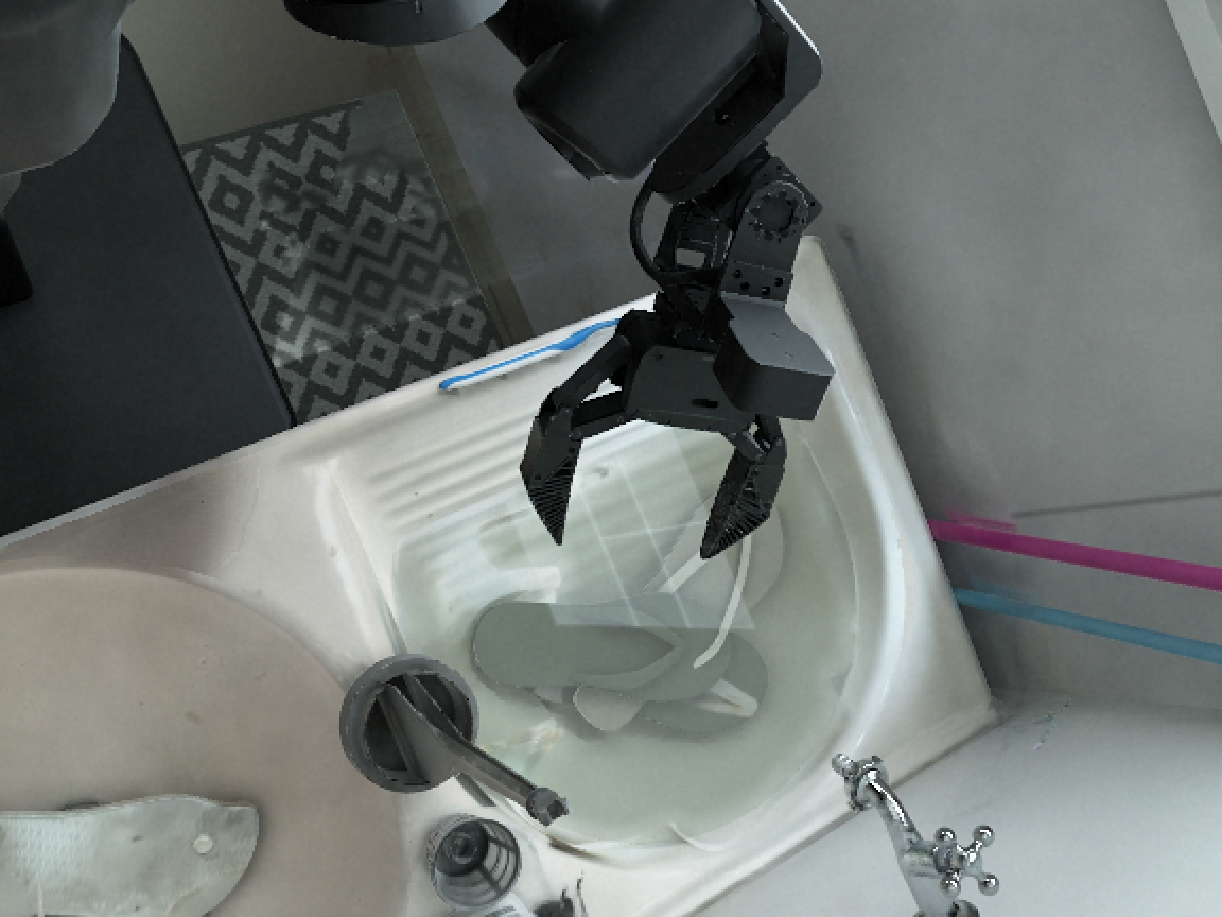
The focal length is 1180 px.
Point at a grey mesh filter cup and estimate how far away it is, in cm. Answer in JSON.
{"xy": [457, 854], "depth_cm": 90.1}
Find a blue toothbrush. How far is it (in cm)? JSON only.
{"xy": [578, 340], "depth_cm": 96.0}
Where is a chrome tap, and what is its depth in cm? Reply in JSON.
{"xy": [943, 869], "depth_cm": 74.4}
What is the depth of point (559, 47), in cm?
57.1
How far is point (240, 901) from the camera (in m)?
0.969
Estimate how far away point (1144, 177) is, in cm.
80.5
